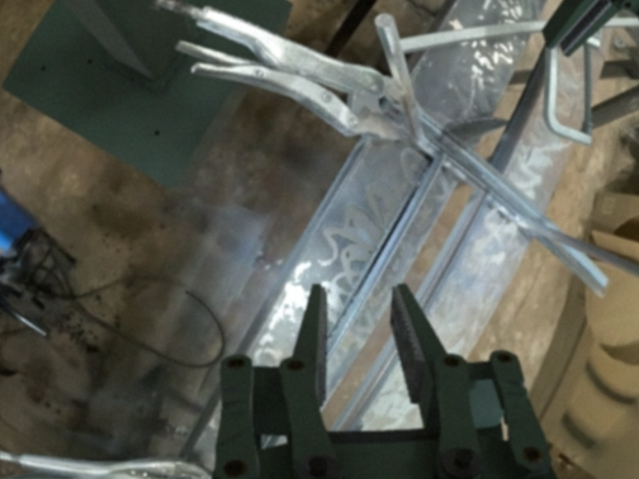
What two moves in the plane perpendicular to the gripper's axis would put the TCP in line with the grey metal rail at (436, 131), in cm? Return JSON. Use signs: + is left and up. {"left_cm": -8.4, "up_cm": 8.5}
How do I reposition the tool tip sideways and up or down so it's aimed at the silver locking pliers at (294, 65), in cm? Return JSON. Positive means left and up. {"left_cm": 4.0, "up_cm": 13.2}
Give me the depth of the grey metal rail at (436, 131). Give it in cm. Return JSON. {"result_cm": 34.8}
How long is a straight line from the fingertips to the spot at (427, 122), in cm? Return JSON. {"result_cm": 21.9}
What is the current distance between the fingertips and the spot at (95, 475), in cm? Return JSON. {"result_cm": 30.5}
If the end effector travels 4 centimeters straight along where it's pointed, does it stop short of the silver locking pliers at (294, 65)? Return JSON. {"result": true}
